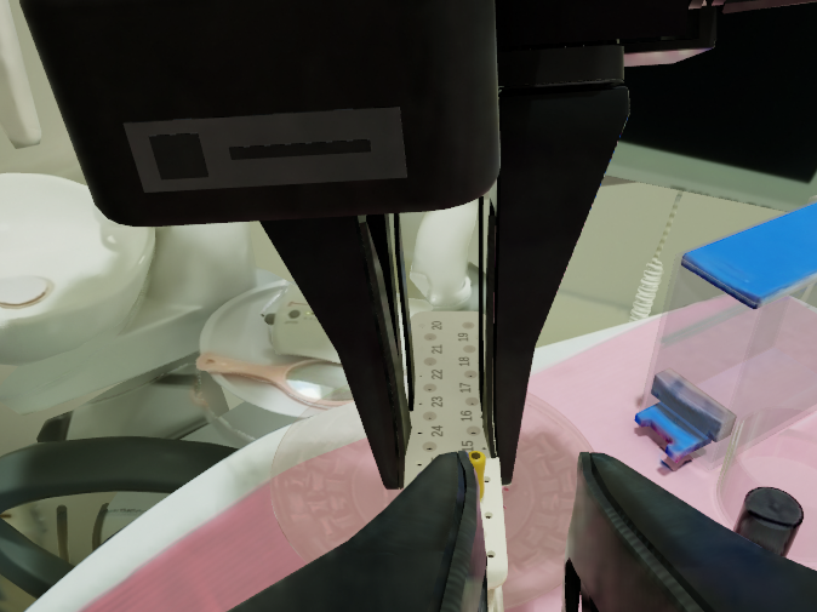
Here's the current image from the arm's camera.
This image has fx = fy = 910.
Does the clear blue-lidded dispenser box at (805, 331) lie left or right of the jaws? right
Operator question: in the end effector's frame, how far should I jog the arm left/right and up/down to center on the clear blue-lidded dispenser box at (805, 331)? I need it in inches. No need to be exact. right 5, then down 4
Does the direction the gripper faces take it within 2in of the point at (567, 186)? Yes
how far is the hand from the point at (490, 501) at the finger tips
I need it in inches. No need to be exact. 3
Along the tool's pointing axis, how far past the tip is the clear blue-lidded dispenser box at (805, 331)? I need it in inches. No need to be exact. 10
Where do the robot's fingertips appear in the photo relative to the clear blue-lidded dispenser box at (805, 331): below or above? Below
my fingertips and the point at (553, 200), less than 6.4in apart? Yes
